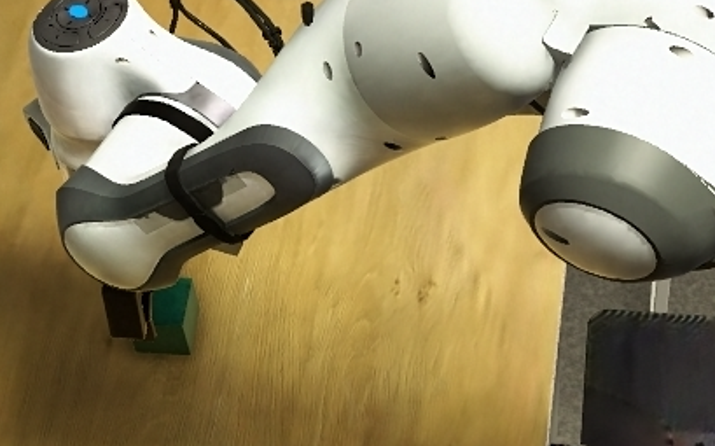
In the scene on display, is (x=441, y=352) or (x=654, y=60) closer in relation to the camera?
(x=654, y=60)

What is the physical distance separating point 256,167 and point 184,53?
0.634 feet

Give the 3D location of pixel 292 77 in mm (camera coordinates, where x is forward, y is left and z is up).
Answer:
(1067, 38, 85)

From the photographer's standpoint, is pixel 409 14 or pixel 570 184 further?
pixel 409 14

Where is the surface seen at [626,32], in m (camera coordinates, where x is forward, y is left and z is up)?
(0.958, -0.141, 0.100)

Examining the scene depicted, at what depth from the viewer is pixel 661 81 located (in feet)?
3.076

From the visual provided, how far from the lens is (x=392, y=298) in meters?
1.620

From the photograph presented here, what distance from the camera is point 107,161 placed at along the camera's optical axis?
1.208 m

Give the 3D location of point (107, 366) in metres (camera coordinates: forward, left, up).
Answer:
(1.602, 0.219, -0.126)

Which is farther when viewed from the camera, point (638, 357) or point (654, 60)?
point (638, 357)

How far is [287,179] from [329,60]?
80mm

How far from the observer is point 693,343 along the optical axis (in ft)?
5.485

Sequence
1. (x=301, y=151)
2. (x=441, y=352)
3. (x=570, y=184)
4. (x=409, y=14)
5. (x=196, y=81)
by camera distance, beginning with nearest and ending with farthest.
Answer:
(x=570, y=184) < (x=409, y=14) < (x=301, y=151) < (x=196, y=81) < (x=441, y=352)

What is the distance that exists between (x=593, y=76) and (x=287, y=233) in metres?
0.745

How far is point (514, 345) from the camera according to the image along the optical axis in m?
1.583

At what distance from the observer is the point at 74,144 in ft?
4.279

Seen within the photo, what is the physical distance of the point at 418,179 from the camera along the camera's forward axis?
1.692 m

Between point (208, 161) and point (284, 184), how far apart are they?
5.2cm

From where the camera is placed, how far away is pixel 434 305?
1.612 meters

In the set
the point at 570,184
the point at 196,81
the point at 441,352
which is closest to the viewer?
the point at 570,184

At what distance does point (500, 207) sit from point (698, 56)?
2.382 ft

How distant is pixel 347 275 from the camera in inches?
64.45

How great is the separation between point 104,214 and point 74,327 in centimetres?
46.6
